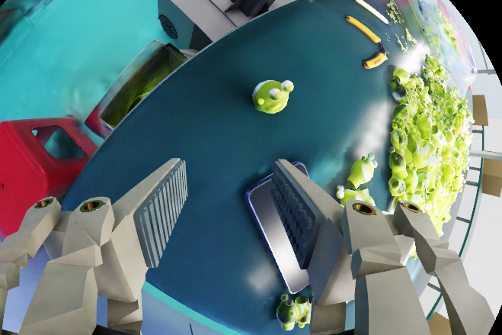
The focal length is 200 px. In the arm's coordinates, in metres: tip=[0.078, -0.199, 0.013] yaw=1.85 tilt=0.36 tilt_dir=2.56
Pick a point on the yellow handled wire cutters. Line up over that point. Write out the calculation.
Yellow handled wire cutters: at (375, 63)
Spot straight below the gripper: (200, 167)
Error right in the image ≈ 0.288 m
Error up in the image ≈ 0.190 m
Image right, in the arm's axes = (cos(yaw), sin(yaw)) = (cos(1.85), sin(1.85)) = (-0.276, 0.961)
Image up, in the arm's axes = (-sin(yaw), cos(yaw)) = (-0.961, -0.276)
Move = error right × image right + error up × image up = 0.288 × (-0.276, 0.961) + 0.190 × (-0.961, -0.276) = (-0.262, 0.224) m
Goal = tip + move = (0.078, -0.199) + (-0.262, 0.224) = (-0.184, 0.025) m
Length of the move = √((-0.262)² + 0.224²) = 0.345 m
Already lined up (within 0.02 m)? 0.345 ≥ 0.02, so no
